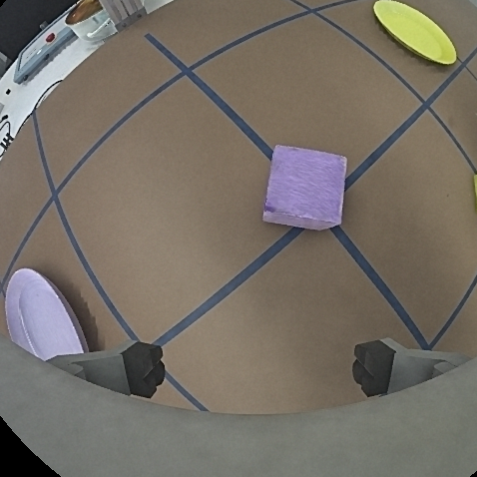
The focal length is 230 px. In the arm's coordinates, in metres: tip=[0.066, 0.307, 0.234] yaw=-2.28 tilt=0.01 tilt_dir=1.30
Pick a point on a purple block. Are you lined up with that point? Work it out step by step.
Purple block: at (312, 177)
Where the gripper would land: (260, 294)
Error right in the image ≈ 0.042 m
Error up in the image ≈ 0.100 m
Image right, in the arm's axes = (cos(yaw), sin(yaw)) = (cos(-2.28), sin(-2.28)) = (-0.651, -0.759)
Image up, in the arm's axes = (-sin(yaw), cos(yaw)) = (0.759, -0.651)
Move = error right × image right + error up × image up = 0.042 × (-0.651, -0.759) + 0.100 × (0.759, -0.651) = (0.049, -0.097) m
Goal = tip + move = (0.066, 0.307) + (0.049, -0.097) = (0.115, 0.210) m
Length of the move = √(0.049² + (-0.097)²) = 0.109 m
Lined up (within 0.02 m)? 0.109 ≥ 0.02, so no
